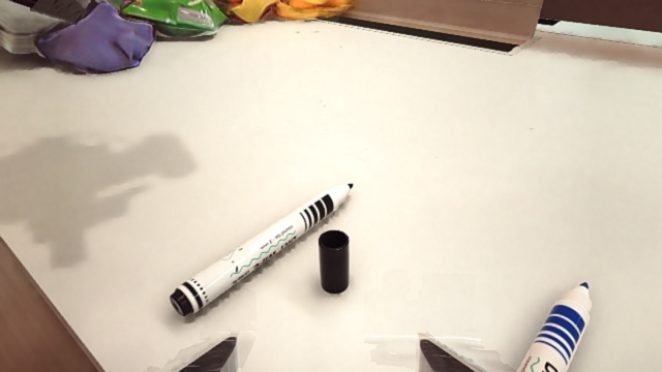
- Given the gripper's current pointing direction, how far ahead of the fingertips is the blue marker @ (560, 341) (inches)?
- 2.9 inches
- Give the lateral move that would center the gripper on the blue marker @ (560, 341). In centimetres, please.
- 9.4 centimetres to the right
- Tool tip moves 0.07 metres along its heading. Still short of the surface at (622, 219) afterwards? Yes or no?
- yes
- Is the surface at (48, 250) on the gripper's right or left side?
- left
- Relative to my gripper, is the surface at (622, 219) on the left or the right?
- right
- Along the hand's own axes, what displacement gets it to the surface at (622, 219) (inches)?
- 7.1 inches to the right, 0.8 inches down, 6.6 inches forward
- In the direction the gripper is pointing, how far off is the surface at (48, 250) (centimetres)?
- 15.3 centimetres
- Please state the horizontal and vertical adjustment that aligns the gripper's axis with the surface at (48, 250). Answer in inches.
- 6.5 inches to the left, 1.4 inches down
